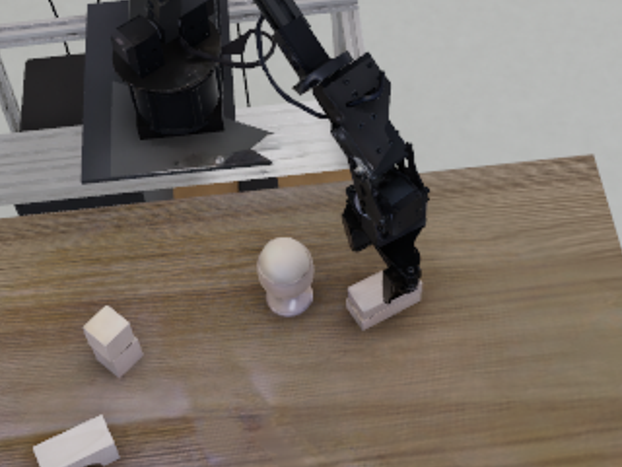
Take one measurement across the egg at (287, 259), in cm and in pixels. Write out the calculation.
Physical size ≈ 4.1 cm
Opposite edges: (260, 259), (308, 259)
Apparent size = 308 - 260 = 48 px
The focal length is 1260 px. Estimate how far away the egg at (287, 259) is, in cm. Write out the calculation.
Depth = focal length * physical size / apparent size = 1260 * 4.1 / 48 = 107.6 cm
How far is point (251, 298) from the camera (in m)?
1.142
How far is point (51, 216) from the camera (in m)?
1.219
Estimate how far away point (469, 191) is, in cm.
119.7
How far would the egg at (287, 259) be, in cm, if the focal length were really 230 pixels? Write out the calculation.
Depth = focal length * physical size / apparent size = 230 * 4.1 / 48 = 19.6 cm
